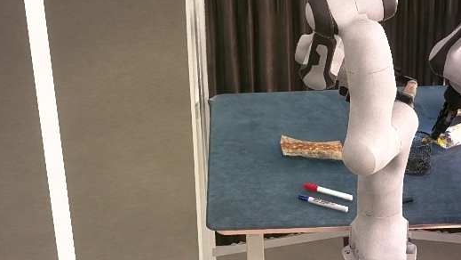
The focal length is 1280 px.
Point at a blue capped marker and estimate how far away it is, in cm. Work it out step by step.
Position in the image: (337, 207)
Edge pixels: (308, 199), (348, 209)
Size in pixels = sqrt((348 - 308)**2 + (209 - 199)**2) = 41 px
Physical size ~ 11.5 cm
Depth = focal length * physical size / size in pixels = 1280 * 11.5 / 41 = 359.0 cm
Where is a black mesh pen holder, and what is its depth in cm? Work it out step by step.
Position in the image: (412, 170)
Edge pixels: (416, 176), (427, 132)
Size in pixels = sqrt((427 - 416)**2 + (176 - 132)**2) = 45 px
Physical size ~ 12.4 cm
Depth = focal length * physical size / size in pixels = 1280 * 12.4 / 45 = 352.7 cm
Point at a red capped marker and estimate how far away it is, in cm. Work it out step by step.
Position in the image: (349, 197)
Edge pixels: (317, 188), (352, 198)
Size in pixels = sqrt((352 - 317)**2 + (198 - 188)**2) = 36 px
Physical size ~ 10.3 cm
Depth = focal length * physical size / size in pixels = 1280 * 10.3 / 36 = 366.2 cm
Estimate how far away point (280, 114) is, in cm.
389.6
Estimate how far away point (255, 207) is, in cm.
346.3
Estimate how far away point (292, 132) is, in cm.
380.0
